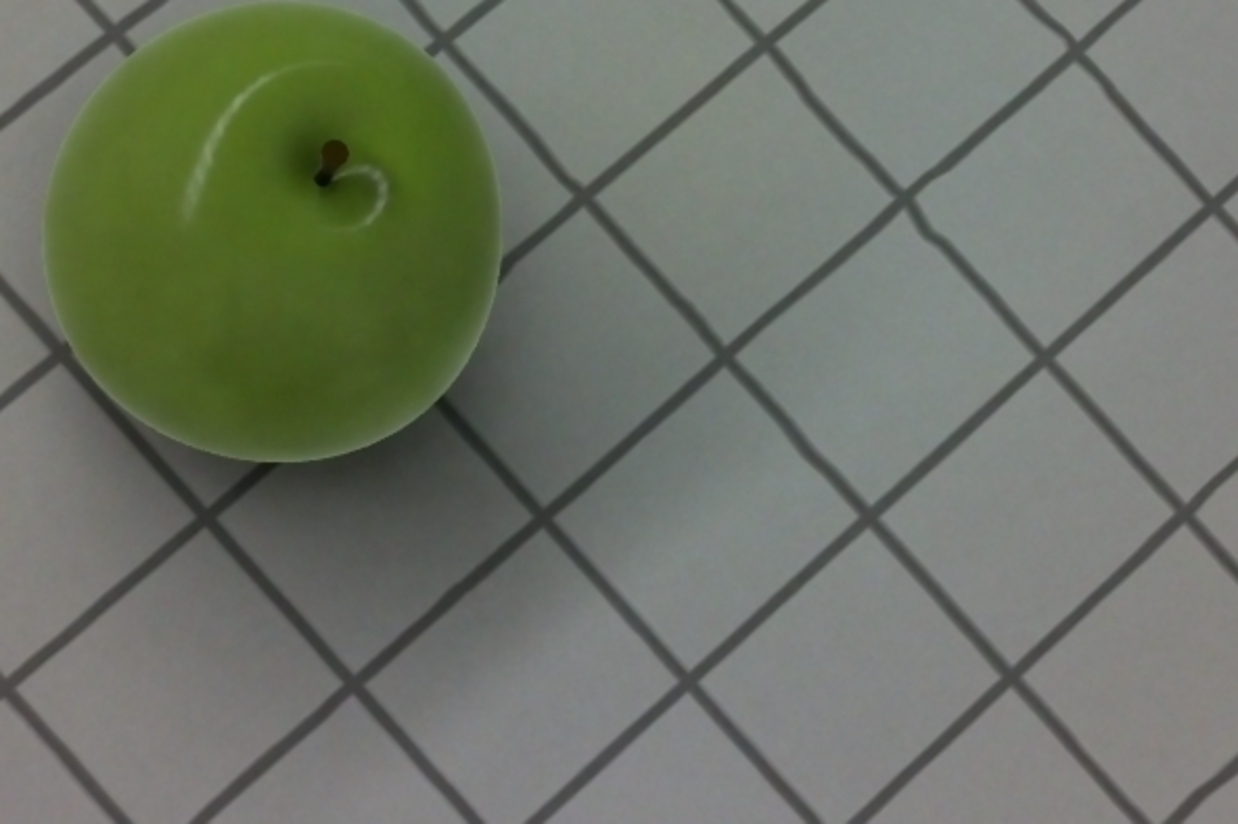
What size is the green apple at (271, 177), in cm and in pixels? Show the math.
Physical size: about 7.9 cm
Edges: (271, 0), (271, 462)
Size in pixels = 462 - 0 = 462 px
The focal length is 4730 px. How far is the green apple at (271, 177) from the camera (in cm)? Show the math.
Distance = focal length * physical size / size in pixels = 4730 * 7.9 / 462 = 80.9 cm
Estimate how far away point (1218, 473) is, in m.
0.895
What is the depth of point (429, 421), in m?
0.862
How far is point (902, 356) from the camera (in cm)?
88.6
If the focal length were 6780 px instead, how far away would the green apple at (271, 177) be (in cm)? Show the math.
Distance = focal length * physical size / size in pixels = 6780 * 7.9 / 462 = 115.9 cm
